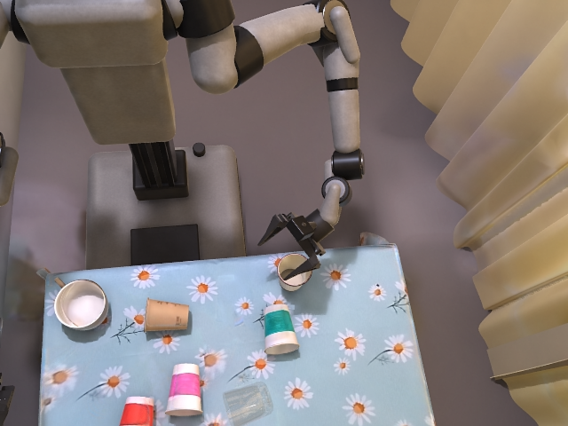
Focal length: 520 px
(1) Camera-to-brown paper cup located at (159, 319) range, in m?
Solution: 1.105
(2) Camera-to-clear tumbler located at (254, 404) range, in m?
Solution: 1.050
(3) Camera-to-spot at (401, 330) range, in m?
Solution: 1.206
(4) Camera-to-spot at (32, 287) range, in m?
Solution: 1.662
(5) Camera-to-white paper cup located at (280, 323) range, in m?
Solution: 1.123
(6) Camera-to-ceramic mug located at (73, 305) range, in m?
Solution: 1.155
